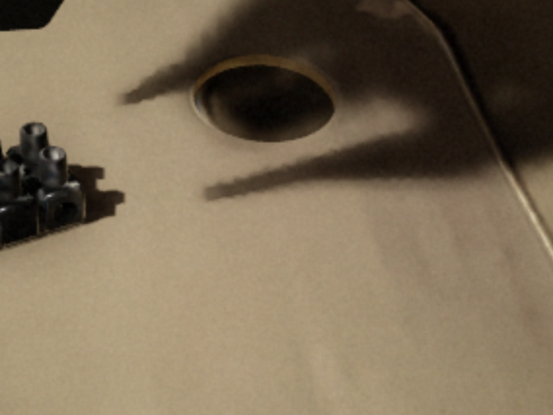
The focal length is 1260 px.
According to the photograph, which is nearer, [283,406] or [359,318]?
[283,406]

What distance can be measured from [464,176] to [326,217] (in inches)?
1.47

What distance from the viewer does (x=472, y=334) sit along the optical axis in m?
0.253

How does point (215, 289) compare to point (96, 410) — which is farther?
point (215, 289)

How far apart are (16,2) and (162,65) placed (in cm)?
9.8

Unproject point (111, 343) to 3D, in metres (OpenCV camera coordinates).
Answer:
(-0.032, 0.026, 0.243)

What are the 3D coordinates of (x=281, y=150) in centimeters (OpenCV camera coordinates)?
(0.1, -1.3, 29.7)

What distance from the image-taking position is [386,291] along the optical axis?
0.857 ft

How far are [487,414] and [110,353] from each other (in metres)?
0.072

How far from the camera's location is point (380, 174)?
293mm

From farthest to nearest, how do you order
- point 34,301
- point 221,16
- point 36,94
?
point 221,16, point 36,94, point 34,301

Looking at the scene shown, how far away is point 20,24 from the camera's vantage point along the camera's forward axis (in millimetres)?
227

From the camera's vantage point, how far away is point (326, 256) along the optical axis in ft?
0.881

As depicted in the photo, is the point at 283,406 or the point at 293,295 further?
the point at 293,295

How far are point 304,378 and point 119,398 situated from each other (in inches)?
1.40

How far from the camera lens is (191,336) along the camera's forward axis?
0.246 m

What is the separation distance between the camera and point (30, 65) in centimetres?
31.5

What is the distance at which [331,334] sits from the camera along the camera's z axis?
0.250 m

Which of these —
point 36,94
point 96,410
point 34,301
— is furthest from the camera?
point 36,94

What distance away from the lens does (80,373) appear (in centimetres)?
23.6

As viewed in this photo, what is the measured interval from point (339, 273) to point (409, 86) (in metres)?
0.074

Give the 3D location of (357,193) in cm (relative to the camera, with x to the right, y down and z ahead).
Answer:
(1.8, -0.3, 28.6)
